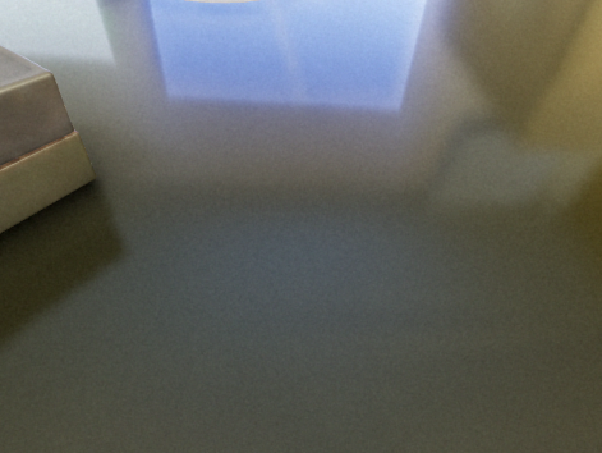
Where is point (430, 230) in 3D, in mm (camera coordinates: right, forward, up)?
(70, 210, -5)

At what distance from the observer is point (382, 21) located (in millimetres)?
402

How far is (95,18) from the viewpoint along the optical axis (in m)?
0.349

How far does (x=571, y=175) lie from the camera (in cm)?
25.4

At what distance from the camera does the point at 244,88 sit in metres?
0.296

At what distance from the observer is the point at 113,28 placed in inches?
13.37

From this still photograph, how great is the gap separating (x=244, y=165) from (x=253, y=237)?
54 mm

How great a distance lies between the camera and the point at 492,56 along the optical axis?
0.372 m

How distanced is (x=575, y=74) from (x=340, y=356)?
14.06 inches

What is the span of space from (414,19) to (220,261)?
0.335m

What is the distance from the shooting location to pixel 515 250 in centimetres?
20.3

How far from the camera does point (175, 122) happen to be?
0.263 metres

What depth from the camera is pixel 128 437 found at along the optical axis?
132 millimetres

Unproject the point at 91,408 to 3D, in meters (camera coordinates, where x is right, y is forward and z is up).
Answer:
(-0.068, 0.138, -0.063)

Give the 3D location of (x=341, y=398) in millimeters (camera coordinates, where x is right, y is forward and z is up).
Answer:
(16, 142, -65)
